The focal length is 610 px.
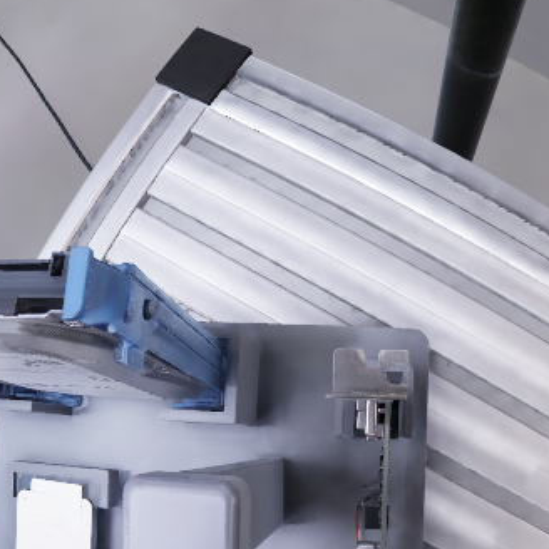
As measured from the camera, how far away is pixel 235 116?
1.057ft

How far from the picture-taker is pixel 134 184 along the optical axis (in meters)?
0.321

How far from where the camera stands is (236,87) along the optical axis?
334 millimetres

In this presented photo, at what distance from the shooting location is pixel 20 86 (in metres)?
1.190

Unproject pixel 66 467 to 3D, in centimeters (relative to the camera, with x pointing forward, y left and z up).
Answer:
(26.7, 10.1, -8.5)

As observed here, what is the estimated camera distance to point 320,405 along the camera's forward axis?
0.883 ft

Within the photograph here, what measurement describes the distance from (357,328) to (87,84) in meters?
1.056

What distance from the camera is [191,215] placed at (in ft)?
1.020

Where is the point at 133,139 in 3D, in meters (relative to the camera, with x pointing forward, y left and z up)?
(0.329, 0.079, 0.075)

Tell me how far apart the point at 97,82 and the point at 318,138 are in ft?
3.198

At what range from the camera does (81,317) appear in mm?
128

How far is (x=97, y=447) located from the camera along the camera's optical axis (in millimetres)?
279

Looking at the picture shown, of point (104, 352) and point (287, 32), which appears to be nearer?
point (104, 352)

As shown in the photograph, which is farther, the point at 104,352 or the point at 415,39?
the point at 415,39

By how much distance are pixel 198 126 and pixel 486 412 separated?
20.8 cm

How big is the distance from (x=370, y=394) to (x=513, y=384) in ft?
0.468
